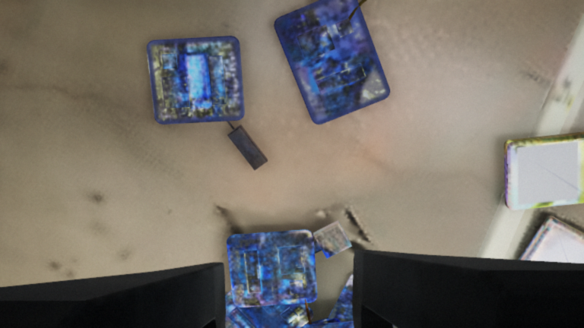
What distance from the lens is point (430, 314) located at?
65 mm

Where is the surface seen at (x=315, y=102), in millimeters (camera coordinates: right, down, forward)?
(8, -22, 211)

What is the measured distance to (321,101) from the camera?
0.693 feet

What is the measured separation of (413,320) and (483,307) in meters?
0.024

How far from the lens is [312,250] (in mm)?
222

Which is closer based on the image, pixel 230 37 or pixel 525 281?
pixel 525 281

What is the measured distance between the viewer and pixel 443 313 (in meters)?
0.061

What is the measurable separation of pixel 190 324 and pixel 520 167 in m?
0.160

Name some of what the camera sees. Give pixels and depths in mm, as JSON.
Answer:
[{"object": "blue circuit board", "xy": [184, 72], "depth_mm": 208}]

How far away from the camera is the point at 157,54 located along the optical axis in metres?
0.207

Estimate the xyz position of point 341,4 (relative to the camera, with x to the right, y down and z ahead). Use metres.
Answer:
(0.017, -0.055, 0.203)

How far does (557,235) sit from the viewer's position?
0.221 metres

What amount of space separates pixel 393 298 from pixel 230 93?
0.458 ft

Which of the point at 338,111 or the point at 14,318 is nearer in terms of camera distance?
the point at 14,318

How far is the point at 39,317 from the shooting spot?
0.048 metres

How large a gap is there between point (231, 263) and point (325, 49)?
86 mm

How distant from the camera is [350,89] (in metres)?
0.210

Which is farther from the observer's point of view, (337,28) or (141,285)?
(337,28)
